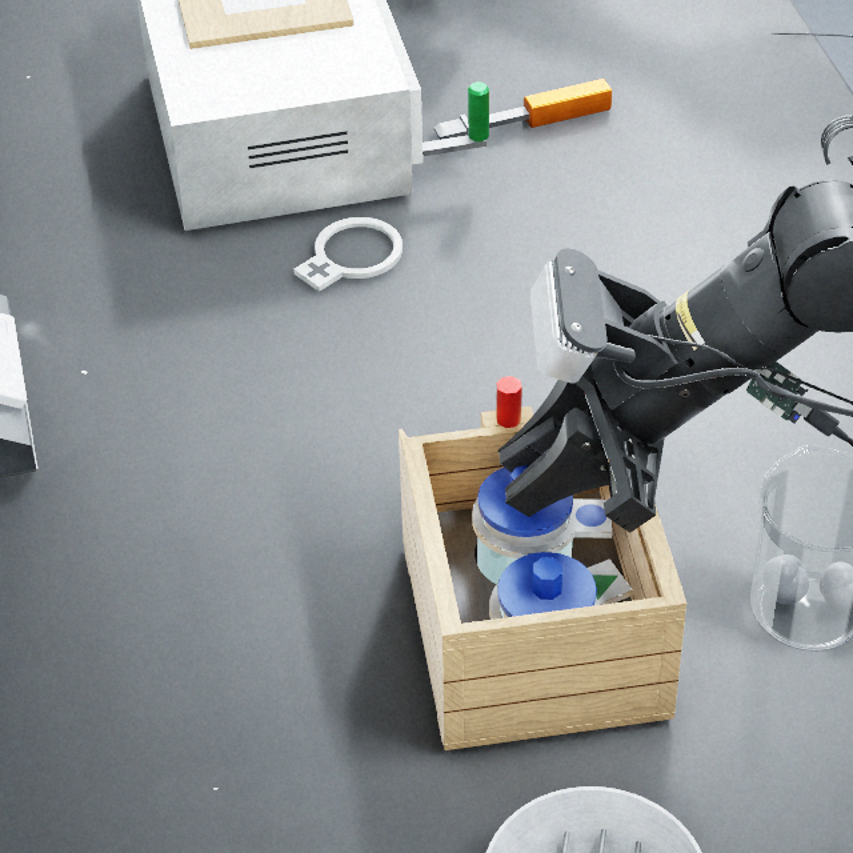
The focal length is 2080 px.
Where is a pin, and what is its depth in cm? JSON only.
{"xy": [509, 405], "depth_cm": 119.0}
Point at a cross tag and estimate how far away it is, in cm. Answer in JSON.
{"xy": [312, 268], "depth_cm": 143.8}
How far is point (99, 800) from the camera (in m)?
1.14
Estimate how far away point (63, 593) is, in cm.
124.2
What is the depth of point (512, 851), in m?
1.06
